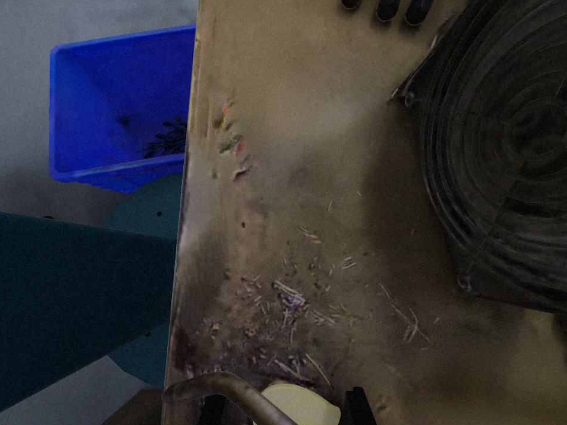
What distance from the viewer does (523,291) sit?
8.2 centimetres

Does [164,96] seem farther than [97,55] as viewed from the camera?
Yes

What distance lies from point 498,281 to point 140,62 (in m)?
1.006

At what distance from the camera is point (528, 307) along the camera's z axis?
8.3 centimetres

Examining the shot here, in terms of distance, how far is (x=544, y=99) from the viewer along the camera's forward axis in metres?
0.068

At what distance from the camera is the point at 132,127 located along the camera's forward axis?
96.1 cm

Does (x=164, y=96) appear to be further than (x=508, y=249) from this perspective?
Yes

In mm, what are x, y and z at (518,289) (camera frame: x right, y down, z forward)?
(87, 29, 83)

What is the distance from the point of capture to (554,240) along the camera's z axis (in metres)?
0.080

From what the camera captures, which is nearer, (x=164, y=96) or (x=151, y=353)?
(x=151, y=353)

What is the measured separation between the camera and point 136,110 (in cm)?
94.2

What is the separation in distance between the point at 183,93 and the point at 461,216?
1.032m

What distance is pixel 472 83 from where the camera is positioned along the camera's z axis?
0.104 m

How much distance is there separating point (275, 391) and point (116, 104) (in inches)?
44.11

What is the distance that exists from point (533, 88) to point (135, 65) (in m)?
0.995

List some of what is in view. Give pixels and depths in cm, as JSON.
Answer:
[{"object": "tube", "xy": [246, 401], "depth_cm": 3.6}, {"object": "cable sheaf", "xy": [418, 6], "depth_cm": 13.5}]

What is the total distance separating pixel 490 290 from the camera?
0.322ft

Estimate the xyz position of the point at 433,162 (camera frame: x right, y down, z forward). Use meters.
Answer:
(0.084, -0.027, 0.127)
